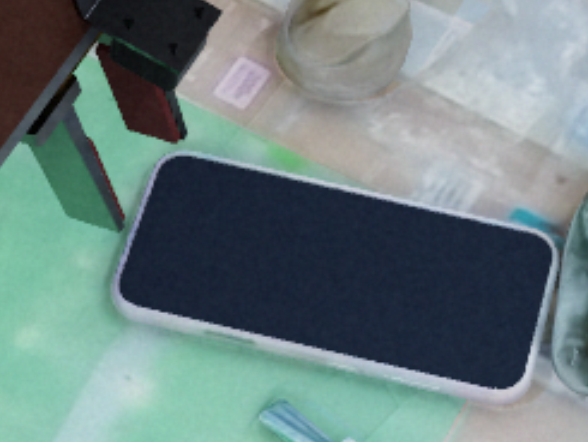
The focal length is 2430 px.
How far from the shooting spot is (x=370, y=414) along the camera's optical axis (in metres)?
0.922

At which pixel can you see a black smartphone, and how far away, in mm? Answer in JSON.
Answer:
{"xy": [265, 253], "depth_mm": 947}

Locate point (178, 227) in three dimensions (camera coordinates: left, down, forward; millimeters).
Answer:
(45, 2, 954)

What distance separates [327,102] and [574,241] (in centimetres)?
12.6

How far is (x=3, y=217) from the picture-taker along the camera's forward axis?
96.8 centimetres

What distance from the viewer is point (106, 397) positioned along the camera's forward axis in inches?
36.43

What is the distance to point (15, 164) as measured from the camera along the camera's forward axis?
3.220 feet

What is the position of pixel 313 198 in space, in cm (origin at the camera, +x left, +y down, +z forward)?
(-0.8, -0.9, 96.1)

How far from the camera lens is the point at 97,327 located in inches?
37.06

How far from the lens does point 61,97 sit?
76.5cm

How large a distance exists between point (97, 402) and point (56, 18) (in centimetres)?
22.2

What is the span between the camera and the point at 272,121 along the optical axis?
39.16 inches

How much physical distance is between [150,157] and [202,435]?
5.04 inches

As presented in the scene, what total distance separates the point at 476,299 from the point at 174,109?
16.3 cm

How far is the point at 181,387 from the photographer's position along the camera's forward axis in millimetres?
928
